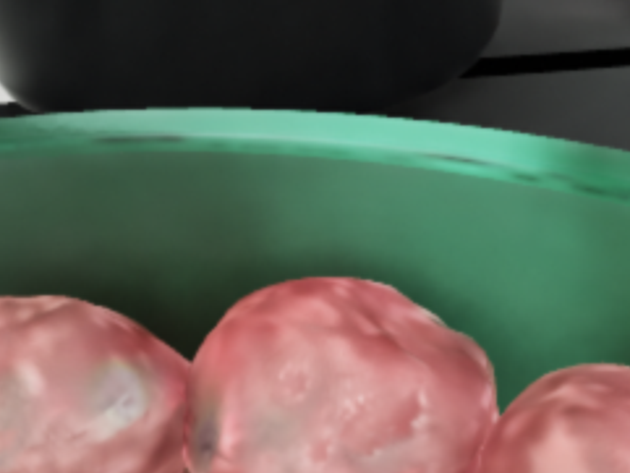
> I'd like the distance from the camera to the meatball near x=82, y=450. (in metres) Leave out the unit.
0.16
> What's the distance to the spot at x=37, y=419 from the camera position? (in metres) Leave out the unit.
0.16
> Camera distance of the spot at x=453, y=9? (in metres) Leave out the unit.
0.62
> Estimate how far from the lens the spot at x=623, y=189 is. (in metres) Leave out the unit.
0.19
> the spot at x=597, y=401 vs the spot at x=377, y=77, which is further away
spot at x=377, y=77
